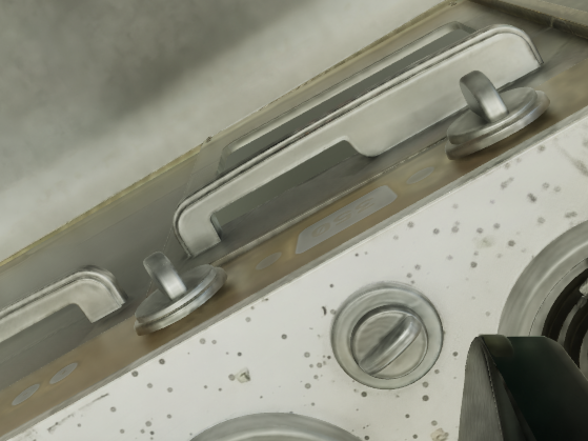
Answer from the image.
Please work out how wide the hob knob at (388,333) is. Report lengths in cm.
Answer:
Something like 3.7 cm.
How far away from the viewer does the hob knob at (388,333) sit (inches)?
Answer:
Close to 17.1 in.
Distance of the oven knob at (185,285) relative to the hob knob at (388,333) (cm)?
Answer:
It comes to 11.0 cm.
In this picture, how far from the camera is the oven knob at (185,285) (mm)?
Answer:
Roughly 485 mm.
